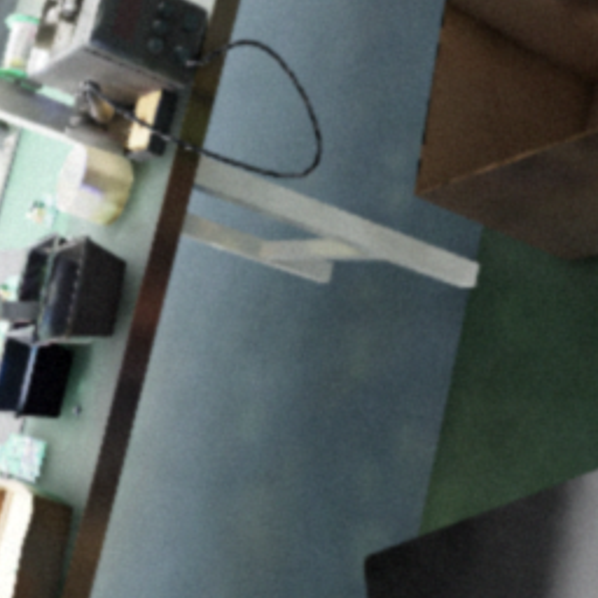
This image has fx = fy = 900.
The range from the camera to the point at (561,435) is 133 cm.
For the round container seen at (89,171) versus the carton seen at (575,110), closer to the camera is the round container.
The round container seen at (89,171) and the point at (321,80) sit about 120 cm from each other.
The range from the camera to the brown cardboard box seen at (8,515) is 107 cm.
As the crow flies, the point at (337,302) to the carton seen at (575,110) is 63 cm.
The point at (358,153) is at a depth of 191 cm.
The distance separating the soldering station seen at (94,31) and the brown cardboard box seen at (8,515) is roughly 58 cm.
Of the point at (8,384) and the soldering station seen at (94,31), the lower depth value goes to the soldering station seen at (94,31).
